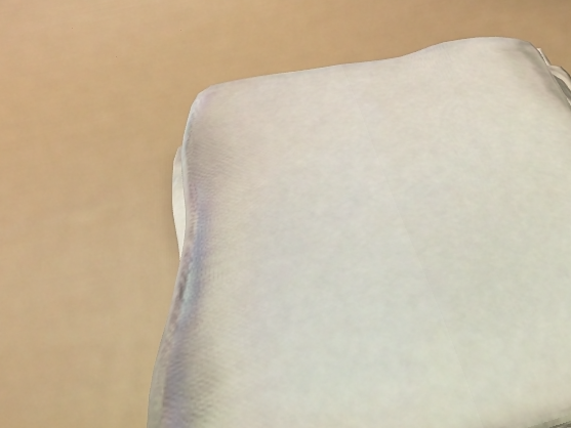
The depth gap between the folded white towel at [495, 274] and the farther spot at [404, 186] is 3 cm.
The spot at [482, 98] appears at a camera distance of 25 cm.
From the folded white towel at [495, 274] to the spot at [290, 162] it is 8 cm.
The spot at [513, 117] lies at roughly 24 cm from the camera.
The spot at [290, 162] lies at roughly 24 cm from the camera.
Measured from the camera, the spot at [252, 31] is 40 cm away.
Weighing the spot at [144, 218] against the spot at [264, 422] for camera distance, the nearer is the spot at [264, 422].
